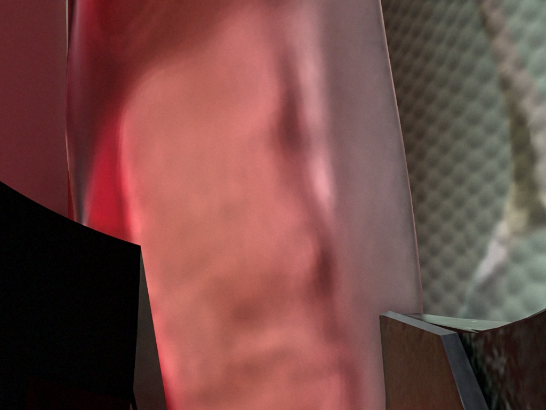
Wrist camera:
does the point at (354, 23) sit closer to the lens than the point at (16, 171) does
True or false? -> true
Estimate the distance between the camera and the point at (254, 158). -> Maybe 4.6 inches.
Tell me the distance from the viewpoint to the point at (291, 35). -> I'd say 4.6 inches.
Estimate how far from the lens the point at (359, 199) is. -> Roughly 4.4 inches from the viewpoint.
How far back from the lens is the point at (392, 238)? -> Its depth is about 4.3 inches.
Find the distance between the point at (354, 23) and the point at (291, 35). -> approx 0.5 inches
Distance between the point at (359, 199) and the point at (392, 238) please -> roughly 0.4 inches
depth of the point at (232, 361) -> Depth: 4.7 inches.
